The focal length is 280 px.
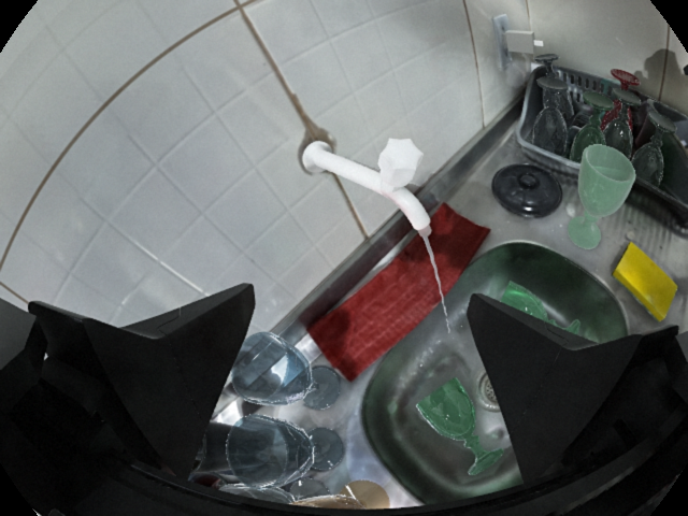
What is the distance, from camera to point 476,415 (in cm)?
37.6

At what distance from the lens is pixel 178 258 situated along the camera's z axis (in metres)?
0.256

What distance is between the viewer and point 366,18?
0.756 feet

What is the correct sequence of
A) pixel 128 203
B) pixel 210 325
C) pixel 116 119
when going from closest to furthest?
pixel 210 325, pixel 116 119, pixel 128 203

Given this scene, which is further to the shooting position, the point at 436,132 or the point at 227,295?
the point at 436,132

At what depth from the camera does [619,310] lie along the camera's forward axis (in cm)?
25.5

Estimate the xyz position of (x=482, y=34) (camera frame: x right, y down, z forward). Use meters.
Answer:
(0.251, -0.405, 0.339)

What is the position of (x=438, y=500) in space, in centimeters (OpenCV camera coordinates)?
(12.7, 32.8, 25.5)

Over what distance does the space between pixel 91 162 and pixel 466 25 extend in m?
0.538

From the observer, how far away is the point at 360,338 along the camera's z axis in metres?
0.398

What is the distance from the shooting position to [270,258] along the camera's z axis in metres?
0.334

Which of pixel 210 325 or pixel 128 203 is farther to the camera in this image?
pixel 128 203

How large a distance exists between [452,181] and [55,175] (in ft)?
1.828

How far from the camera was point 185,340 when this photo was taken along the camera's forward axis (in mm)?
60

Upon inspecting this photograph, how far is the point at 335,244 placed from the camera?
39.3cm

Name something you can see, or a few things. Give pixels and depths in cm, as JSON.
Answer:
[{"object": "white tap knob", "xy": [398, 163], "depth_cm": 17.3}, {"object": "blue goblet", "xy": [253, 453], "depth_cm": 24.6}, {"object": "white wall tap", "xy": [371, 178], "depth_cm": 22.9}, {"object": "light green goblet", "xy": [616, 174], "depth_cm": 24.1}, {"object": "red dish cloth", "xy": [380, 309], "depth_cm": 41.5}]

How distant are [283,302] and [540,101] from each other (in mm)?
727

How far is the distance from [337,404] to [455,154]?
0.472 metres
